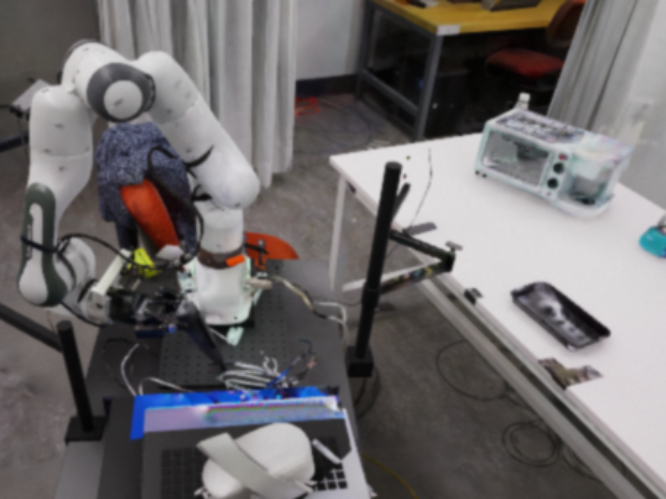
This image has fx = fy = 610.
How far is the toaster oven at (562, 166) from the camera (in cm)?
198.5
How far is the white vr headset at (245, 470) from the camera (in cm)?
100.0
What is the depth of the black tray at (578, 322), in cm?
160.5
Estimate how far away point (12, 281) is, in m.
2.776
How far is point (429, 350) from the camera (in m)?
2.617
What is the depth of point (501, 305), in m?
1.627
